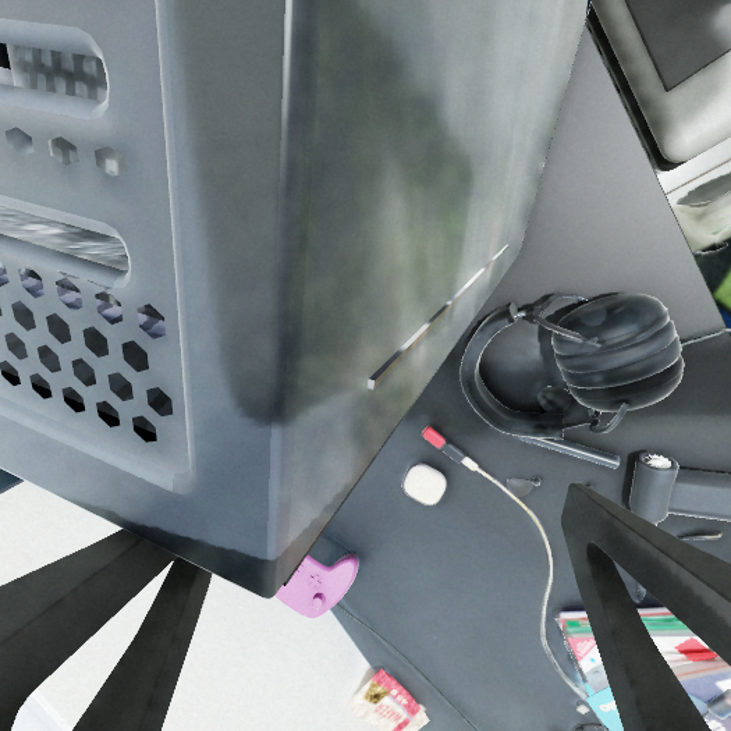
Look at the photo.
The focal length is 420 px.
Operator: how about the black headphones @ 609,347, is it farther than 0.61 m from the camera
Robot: No.
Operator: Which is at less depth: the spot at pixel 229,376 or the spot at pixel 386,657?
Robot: The spot at pixel 229,376.
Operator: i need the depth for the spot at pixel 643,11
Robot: 0.758 m.
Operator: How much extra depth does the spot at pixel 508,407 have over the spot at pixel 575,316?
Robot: 0.125 m.
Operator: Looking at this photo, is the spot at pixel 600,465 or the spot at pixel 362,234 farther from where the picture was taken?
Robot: The spot at pixel 600,465.
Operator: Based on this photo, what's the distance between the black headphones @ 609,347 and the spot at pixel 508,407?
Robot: 0.174 m.
